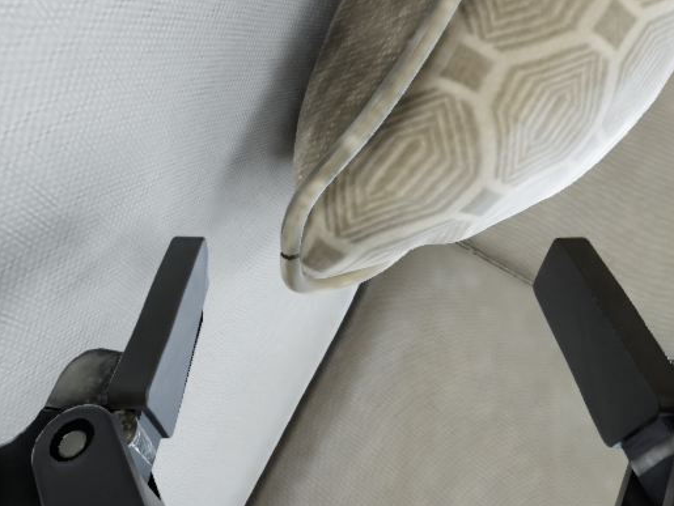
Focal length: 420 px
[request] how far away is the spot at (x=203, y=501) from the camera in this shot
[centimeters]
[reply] 25.6
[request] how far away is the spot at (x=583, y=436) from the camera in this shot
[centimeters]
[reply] 46.4
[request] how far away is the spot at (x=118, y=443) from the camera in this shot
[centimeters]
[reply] 7.0
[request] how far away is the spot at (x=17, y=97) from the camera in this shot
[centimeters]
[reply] 6.5
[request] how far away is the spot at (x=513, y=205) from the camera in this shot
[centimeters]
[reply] 14.6
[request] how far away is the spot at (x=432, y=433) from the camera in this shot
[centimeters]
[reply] 43.6
